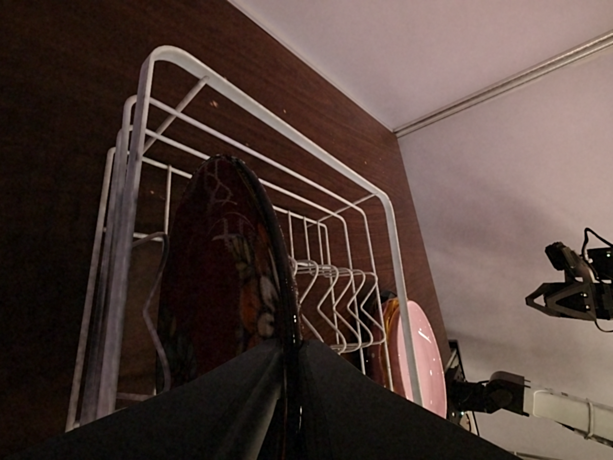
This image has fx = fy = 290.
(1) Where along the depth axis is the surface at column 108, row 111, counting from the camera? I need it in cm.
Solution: 23.3
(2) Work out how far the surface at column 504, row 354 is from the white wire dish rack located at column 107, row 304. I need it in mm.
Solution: 1020
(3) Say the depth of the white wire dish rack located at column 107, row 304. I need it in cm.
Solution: 13.0
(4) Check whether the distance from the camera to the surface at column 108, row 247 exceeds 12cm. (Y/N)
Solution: Y
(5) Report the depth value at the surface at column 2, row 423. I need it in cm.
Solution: 15.2
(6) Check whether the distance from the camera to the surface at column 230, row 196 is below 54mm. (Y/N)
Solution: N
